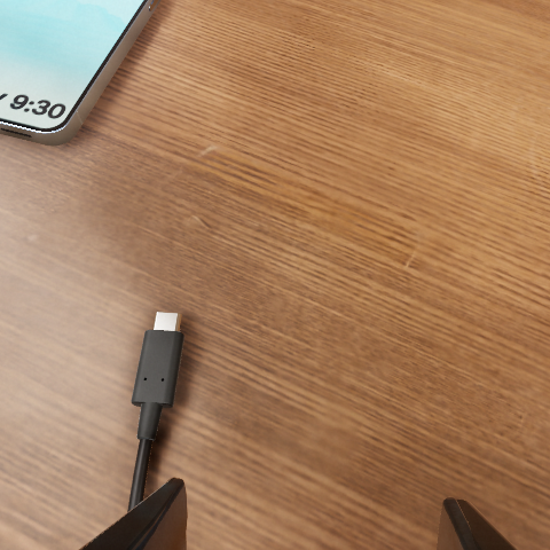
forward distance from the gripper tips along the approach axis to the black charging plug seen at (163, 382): 58 millimetres
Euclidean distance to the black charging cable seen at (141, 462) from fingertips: 69 millimetres
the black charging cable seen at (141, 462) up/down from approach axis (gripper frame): down by 25 millimetres
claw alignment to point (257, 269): left by 23 millimetres and up by 12 millimetres
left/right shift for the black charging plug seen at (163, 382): left by 45 millimetres
